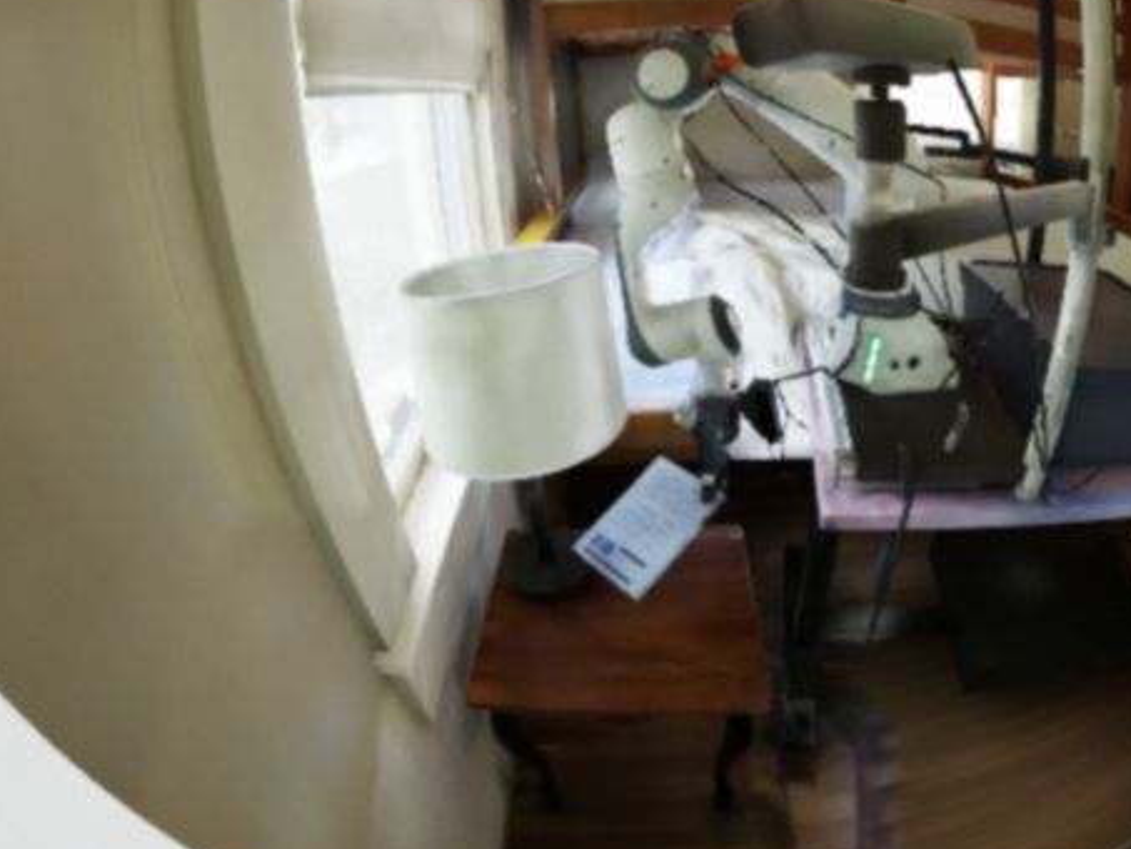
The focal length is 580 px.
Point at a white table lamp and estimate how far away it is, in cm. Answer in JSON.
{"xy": [533, 388], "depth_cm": 62.6}
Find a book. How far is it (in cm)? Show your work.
Position in the image: (637, 550)
Edge pixels: (604, 575), (693, 474)
Size in the image = sqrt((693 - 604)^2 + (575 - 474)^2) = 135 px
Real size: about 19.8 cm
Depth = focal length * real size / size in the image = 580 * 19.8 / 135 = 85.1 cm
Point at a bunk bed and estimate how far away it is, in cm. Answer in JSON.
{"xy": [592, 16], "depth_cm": 138.7}
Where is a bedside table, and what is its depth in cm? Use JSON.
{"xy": [692, 642], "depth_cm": 76.0}
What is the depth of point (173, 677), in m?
0.26
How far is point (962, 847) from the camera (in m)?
0.71
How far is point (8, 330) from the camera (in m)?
0.17
